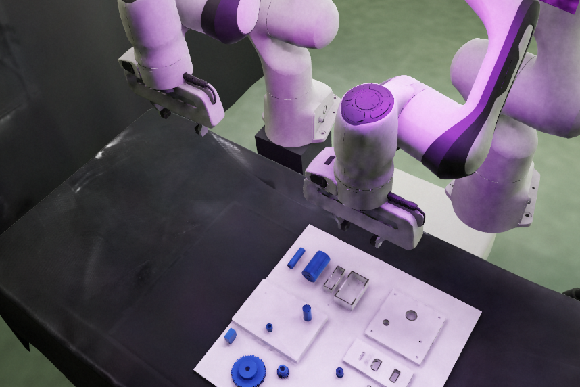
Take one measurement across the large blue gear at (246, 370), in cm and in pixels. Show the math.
Real span ≈ 6.3 cm
Edges: (231, 370), (266, 370)
Span in the image = 266 - 231 = 35 px
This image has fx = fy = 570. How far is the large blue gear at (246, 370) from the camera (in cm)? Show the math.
Depth = focal length · real span / span in the image = 570 · 6.3 / 35 = 102.6 cm
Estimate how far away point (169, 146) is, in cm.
145.0
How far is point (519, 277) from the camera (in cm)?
111.4
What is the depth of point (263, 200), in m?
1.303
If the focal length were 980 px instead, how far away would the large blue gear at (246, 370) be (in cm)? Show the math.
Depth = focal length · real span / span in the image = 980 · 6.3 / 35 = 176.4 cm
